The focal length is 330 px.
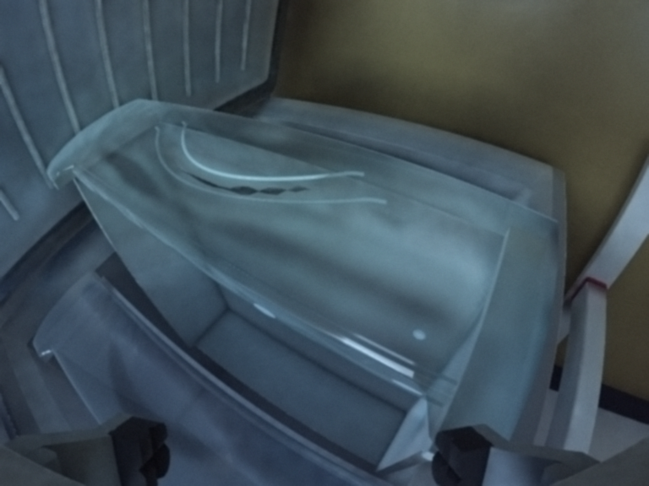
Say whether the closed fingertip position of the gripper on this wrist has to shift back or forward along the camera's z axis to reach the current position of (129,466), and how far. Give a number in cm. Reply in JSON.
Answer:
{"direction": "back", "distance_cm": 2.1}

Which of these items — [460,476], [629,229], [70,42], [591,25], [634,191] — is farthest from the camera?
[629,229]

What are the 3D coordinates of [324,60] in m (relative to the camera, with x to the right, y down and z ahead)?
(-0.001, -0.314, 0.498)

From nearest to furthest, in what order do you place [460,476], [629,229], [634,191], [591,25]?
[460,476] < [591,25] < [634,191] < [629,229]

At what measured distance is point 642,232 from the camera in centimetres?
32.3

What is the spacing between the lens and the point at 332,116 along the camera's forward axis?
1.588 feet

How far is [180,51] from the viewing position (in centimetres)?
29.5

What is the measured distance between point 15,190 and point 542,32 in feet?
1.998

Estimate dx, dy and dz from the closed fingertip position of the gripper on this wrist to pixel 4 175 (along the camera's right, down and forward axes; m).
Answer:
(-0.277, -0.121, 0.106)

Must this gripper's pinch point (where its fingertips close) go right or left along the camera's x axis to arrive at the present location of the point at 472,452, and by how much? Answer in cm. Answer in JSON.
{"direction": "right", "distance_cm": 4.3}

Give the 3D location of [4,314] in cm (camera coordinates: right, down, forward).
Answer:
(-39.5, 8.8, 25.5)

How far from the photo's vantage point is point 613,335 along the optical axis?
487 mm

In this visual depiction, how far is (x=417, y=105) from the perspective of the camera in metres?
0.466

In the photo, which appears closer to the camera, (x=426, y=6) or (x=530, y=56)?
(x=530, y=56)

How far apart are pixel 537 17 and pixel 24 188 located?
0.601 m

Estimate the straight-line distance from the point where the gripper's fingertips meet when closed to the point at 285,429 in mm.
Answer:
179

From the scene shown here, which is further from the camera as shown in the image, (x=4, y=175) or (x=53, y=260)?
(x=53, y=260)

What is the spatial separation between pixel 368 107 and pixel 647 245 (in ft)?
1.786

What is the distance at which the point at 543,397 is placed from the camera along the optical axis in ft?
0.588

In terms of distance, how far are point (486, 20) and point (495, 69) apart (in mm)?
70

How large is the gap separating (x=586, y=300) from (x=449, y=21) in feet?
1.565

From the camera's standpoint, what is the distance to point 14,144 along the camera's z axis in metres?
0.181

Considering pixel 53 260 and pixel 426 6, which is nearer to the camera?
pixel 53 260

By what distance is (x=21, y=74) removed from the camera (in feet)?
0.500

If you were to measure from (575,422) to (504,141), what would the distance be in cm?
41.1

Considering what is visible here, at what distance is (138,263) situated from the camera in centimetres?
35.0

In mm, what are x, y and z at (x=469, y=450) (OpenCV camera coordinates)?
(36, 51, 63)
